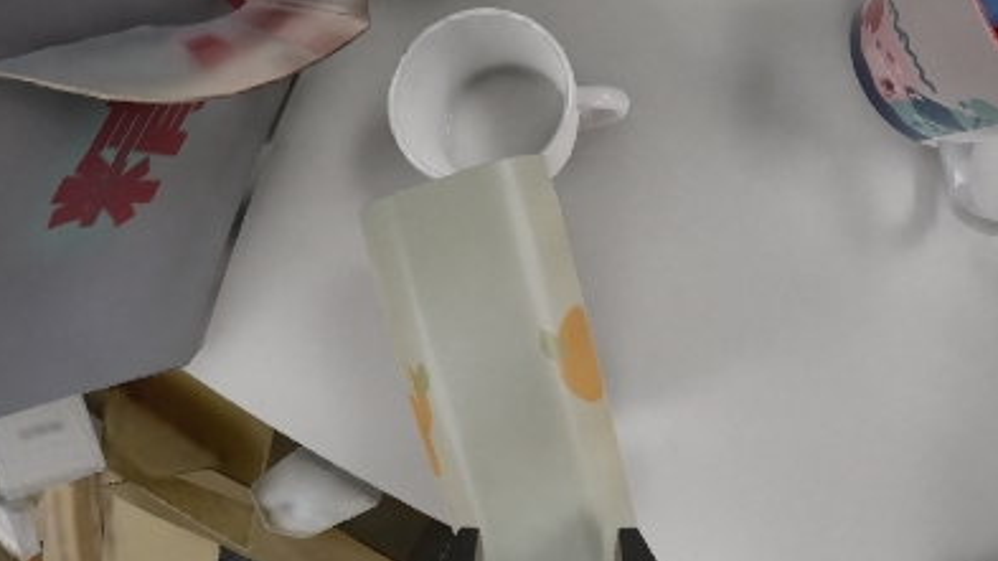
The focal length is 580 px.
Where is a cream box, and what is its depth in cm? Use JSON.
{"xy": [504, 392], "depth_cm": 12.5}
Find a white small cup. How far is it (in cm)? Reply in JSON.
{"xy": [450, 77], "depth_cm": 20.2}
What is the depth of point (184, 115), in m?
0.125
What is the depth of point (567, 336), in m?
0.124
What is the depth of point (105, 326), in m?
0.158
